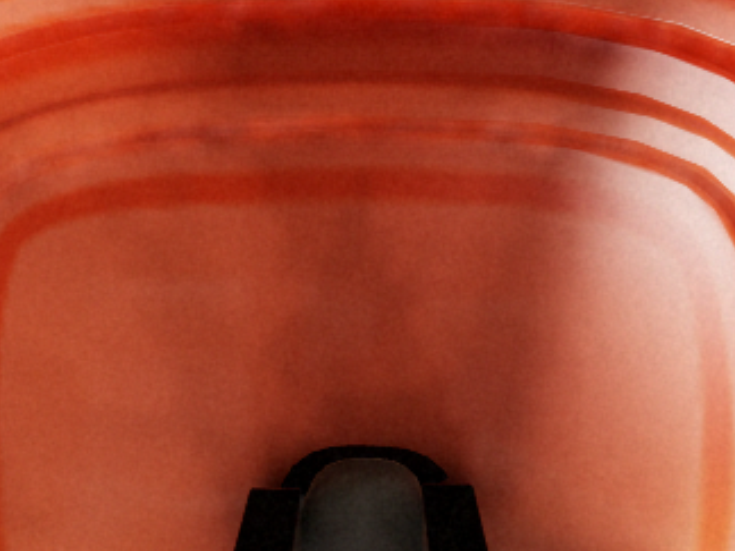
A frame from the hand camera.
The distance between the lens and point (262,193) is 8.4 centimeters.
The camera sees point (94,318) at a depth of 8.8 centimeters.
Along the camera's viewing axis, point (3,55) is 7.9 centimeters out.
The picture puts point (162,520) at a depth of 9.5 centimeters.
Straight-line distance, point (14,411) to point (262,193): 4.8 centimeters.
The distance between the lens and point (191,73) is 8.1 centimeters.
